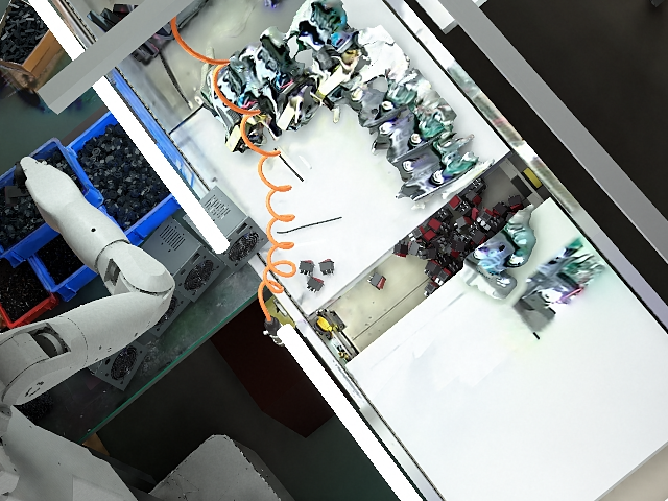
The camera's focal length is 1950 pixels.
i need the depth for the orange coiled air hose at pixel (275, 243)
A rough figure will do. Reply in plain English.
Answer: The distance from the camera to the orange coiled air hose at pixel (275, 243) comes out to 418 cm.
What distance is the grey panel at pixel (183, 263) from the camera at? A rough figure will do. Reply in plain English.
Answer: The grey panel at pixel (183, 263) lies at roughly 458 cm from the camera.
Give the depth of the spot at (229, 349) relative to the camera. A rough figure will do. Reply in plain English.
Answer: From where the picture was taken, the spot at (229, 349) is about 495 cm away.
